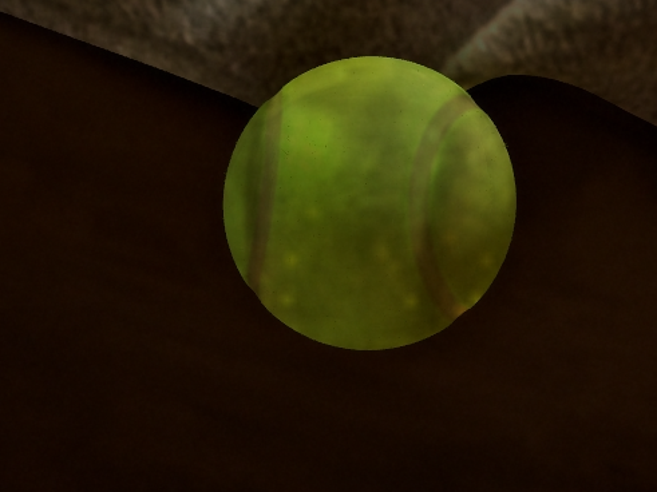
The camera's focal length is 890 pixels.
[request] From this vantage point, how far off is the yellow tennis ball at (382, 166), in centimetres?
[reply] 16.6 centimetres
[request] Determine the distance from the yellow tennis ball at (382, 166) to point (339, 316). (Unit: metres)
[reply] 0.032 metres
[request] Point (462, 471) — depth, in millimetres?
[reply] 238 millimetres
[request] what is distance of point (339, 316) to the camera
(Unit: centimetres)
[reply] 17.6 centimetres
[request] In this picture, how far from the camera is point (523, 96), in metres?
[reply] 0.228 metres
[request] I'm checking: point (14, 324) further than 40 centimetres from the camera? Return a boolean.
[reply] False
